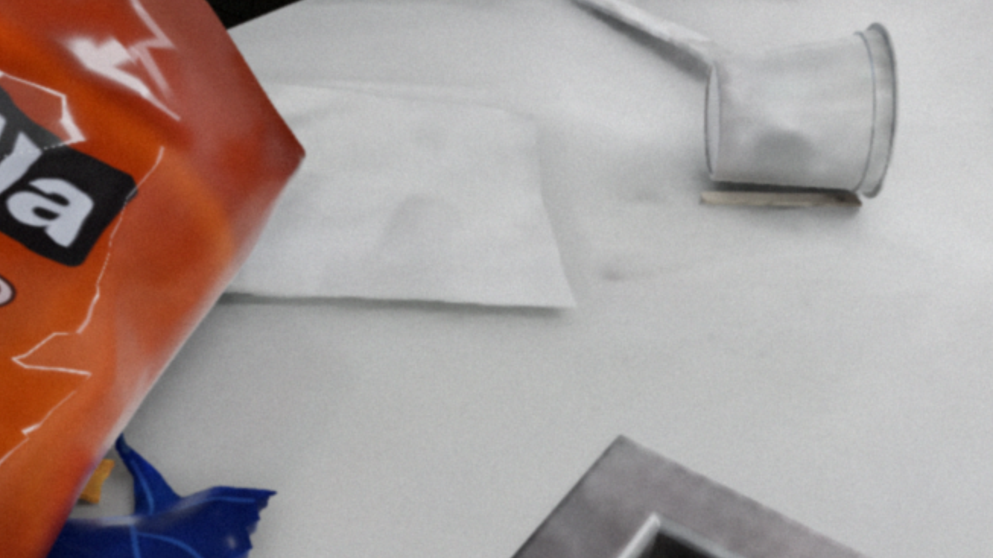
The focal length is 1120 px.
Operator: Compared to 0.09 m, is the plastic cup @ (765, 125) wider?
Robot: no
Operator: How far away from the viewer does the white plastic spoon @ (692, 40) sit?
Robot: 0.392 m
Operator: What's the camera's distance to the plastic cup @ (765, 125)?
Robot: 0.307 m
